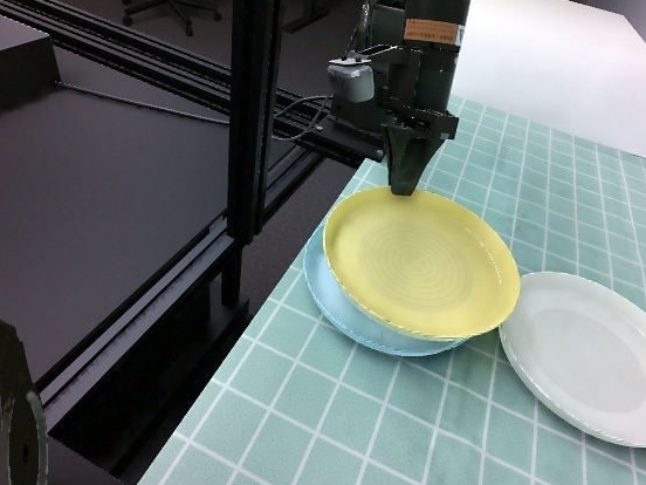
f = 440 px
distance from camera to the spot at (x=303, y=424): 0.326 m
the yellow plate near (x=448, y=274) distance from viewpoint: 0.411 m
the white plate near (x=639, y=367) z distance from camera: 0.420 m
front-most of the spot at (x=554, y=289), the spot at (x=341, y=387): the spot at (x=341, y=387)
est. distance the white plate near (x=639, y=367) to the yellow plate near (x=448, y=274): 0.206 m
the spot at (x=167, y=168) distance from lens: 0.558 m
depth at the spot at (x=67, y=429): 0.340 m
